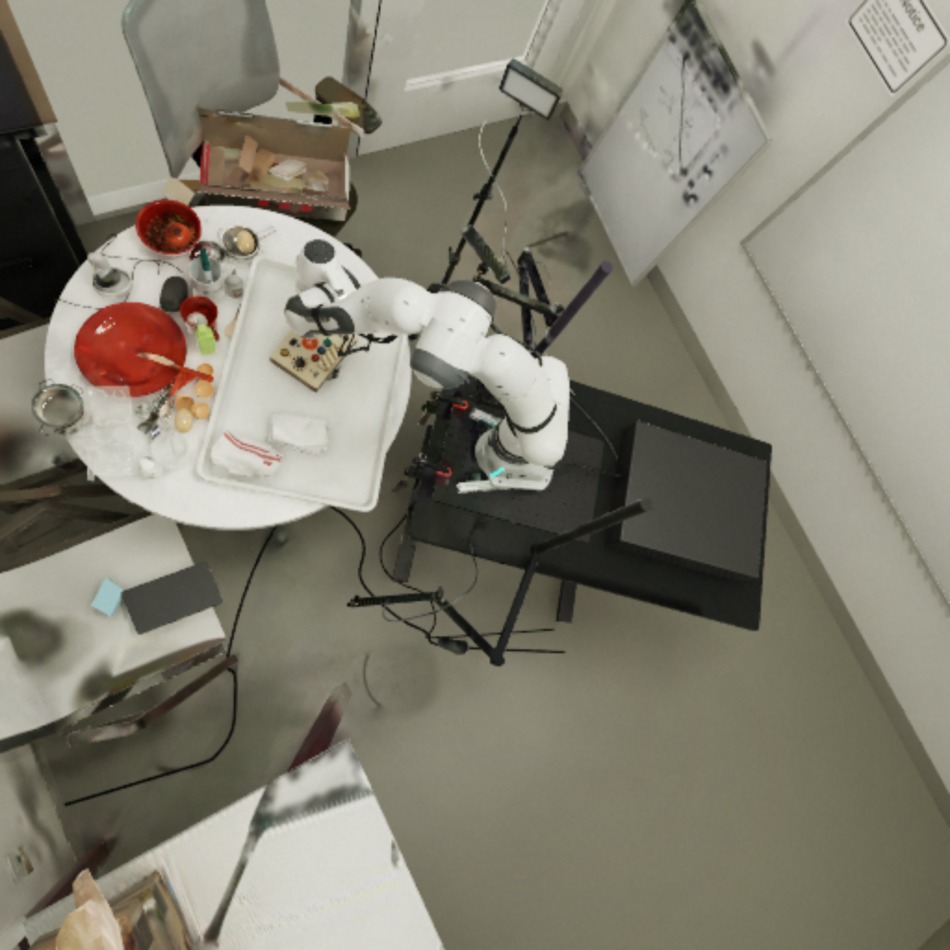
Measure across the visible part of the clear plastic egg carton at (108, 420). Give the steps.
Real size ≈ 22.5 cm
Edges: (106, 386), (112, 476)
Size in the image = √((112 - 106)² + (476 - 386)²) = 90 px
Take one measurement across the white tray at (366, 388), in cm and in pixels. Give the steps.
Real size ≈ 44.7 cm
Edges: (224, 364), (393, 407)
Size in the image = √((393 - 224)² + (407 - 364)²) = 174 px
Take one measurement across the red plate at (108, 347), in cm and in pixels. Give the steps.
Real size ≈ 22.7 cm
Edges: (119, 385), (144, 302)
Size in the image = √((144 - 119)² + (385 - 302)²) = 87 px
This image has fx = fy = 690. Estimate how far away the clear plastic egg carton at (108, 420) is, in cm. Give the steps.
Distance = focal length · real size / size in the image = 690 · 22.5 / 90 = 172.5 cm
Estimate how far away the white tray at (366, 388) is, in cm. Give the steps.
Distance = focal length · real size / size in the image = 690 · 44.7 / 174 = 177.3 cm
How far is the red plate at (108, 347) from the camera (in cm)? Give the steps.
Distance = focal length · real size / size in the image = 690 · 22.7 / 87 = 180.0 cm
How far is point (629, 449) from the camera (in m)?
1.96
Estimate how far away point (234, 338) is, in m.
1.80
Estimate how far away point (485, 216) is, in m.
3.01
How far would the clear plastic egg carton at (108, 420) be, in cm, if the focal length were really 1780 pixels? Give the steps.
Distance = focal length · real size / size in the image = 1780 · 22.5 / 90 = 445.0 cm
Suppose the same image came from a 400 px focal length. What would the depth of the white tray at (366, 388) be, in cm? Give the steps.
Distance = focal length · real size / size in the image = 400 · 44.7 / 174 = 102.8 cm
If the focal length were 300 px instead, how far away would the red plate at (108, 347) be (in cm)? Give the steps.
Distance = focal length · real size / size in the image = 300 · 22.7 / 87 = 78.3 cm
